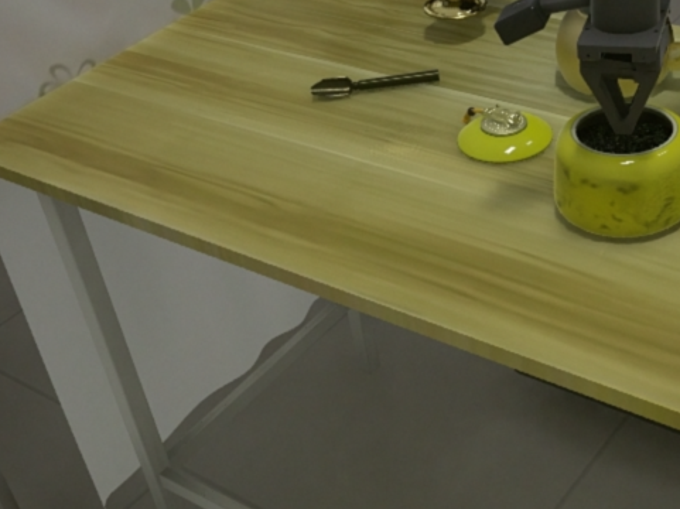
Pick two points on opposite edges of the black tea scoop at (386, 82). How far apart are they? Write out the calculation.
Physical size ≈ 14.7 cm
Edges: (311, 88), (439, 79)
Size in pixels = √((439 − 311)² + (88 − 79)²) = 128 px
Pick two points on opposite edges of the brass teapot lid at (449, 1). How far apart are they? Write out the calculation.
Physical size ≈ 7.7 cm
Edges: (425, 1), (487, 1)
Size in pixels = 487 − 425 = 62 px
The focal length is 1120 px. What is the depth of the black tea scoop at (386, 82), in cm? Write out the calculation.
Distance = focal length × physical size / size in pixels = 1120 × 14.7 / 128 = 128.6 cm
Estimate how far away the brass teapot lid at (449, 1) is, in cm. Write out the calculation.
Distance = focal length × physical size / size in pixels = 1120 × 7.7 / 62 = 139.1 cm
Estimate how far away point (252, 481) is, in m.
1.828
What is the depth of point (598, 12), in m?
0.918
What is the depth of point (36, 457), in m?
1.919
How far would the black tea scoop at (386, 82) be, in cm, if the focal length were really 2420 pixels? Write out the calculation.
Distance = focal length × physical size / size in pixels = 2420 × 14.7 / 128 = 277.9 cm
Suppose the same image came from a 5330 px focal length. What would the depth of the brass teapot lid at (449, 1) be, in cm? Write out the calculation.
Distance = focal length × physical size / size in pixels = 5330 × 7.7 / 62 = 662.0 cm
